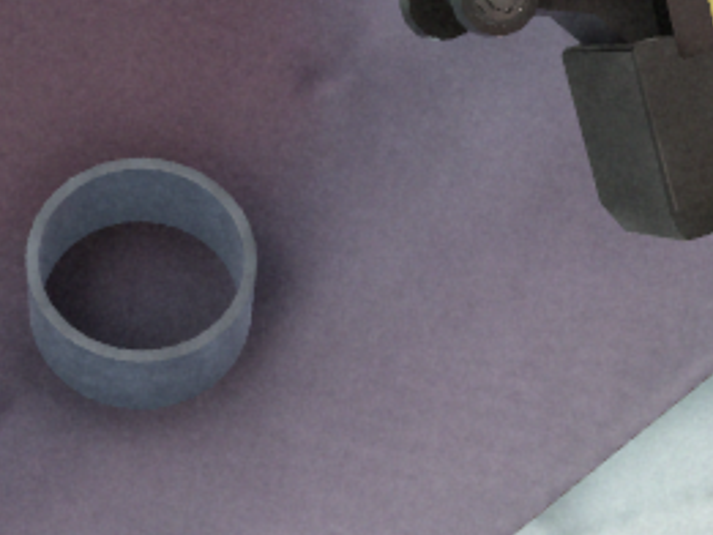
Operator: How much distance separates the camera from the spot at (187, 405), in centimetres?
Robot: Roughly 32.4 centimetres
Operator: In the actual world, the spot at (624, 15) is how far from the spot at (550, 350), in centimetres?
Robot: Roughly 10.8 centimetres
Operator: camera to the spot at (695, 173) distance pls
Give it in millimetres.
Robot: Roughly 229 millimetres
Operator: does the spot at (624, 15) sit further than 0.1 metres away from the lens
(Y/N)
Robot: Y
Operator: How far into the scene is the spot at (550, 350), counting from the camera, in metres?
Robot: Roughly 0.332 metres
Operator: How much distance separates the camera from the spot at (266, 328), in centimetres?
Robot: Roughly 33.0 centimetres
